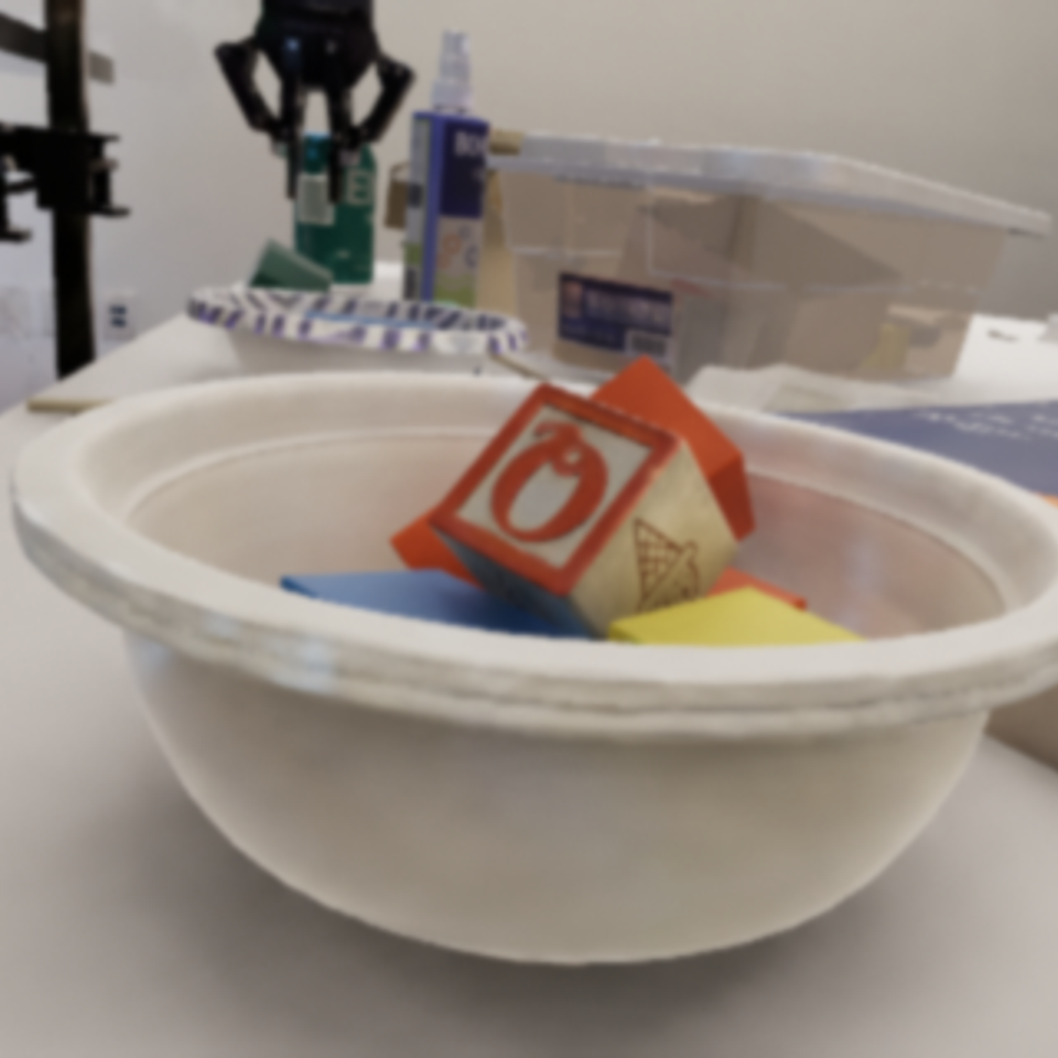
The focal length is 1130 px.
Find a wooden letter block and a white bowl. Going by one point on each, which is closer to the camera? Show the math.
Wooden letter block: at (570, 553), depth ≈ 15.7 cm
White bowl: at (808, 801), depth ≈ 12.4 cm
Depths: 12.4 < 15.7
Closer to the camera: white bowl
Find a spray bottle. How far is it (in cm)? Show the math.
Location: (454, 170)
Opposite edges: (407, 205), (482, 209)
Size in the image = √((482 - 407)² + (209 - 205)²) = 75 px
Physical size ≈ 4.8 cm
Distance = focal length · physical size / size in the image = 1130 · 4.8 / 75 = 72.3 cm
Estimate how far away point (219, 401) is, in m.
0.197
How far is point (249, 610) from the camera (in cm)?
10.5
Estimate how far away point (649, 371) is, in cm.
21.1
